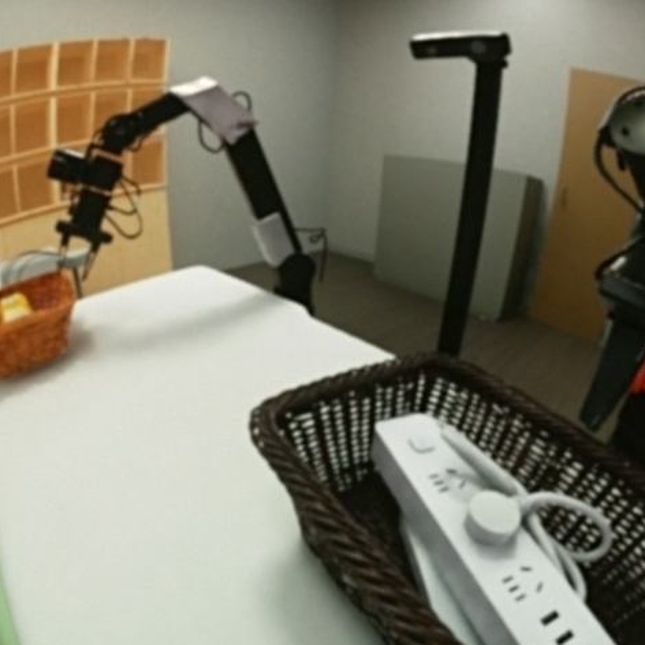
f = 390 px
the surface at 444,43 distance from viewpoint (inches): 14.2
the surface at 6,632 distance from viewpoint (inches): 5.6
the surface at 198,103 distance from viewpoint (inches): 21.3
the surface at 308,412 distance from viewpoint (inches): 10.3
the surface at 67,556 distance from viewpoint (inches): 8.6
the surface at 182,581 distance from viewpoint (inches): 8.5
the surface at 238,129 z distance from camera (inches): 23.1
